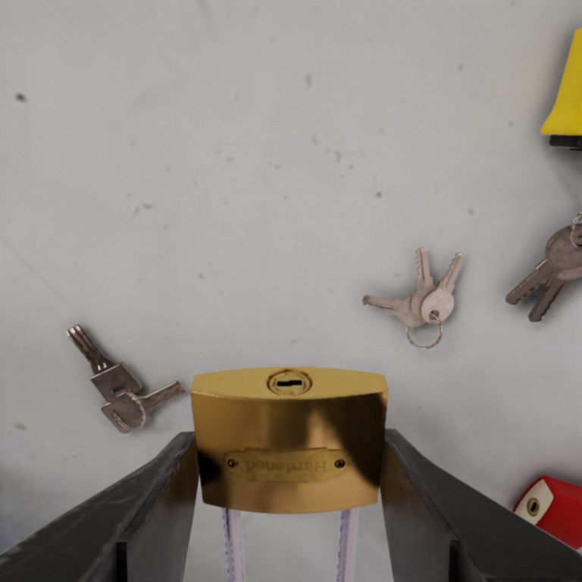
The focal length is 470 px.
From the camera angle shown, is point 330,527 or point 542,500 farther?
point 330,527

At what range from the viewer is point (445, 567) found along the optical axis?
93mm

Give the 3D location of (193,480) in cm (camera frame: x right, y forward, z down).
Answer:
(-3.0, 14.6, 5.8)

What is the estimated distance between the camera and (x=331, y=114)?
0.565 feet

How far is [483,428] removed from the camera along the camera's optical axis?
235mm

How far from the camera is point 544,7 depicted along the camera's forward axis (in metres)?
0.158

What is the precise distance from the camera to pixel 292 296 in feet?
0.669

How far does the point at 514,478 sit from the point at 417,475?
0.535 ft

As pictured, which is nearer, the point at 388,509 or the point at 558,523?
the point at 388,509

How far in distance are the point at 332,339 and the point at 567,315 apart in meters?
0.103

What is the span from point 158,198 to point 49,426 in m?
0.133

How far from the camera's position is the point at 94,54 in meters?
0.164

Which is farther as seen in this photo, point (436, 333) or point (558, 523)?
point (558, 523)

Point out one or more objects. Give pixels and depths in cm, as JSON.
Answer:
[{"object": "brass padlock", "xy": [254, 439], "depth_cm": 13.8}, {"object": "small silver keys", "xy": [407, 308], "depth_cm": 20.1}]

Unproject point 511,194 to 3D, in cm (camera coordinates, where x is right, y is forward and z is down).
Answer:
(8.6, 18.5, -3.8)

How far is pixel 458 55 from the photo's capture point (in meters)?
0.164

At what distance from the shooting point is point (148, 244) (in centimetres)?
19.4

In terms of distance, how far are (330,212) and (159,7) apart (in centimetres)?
9.2
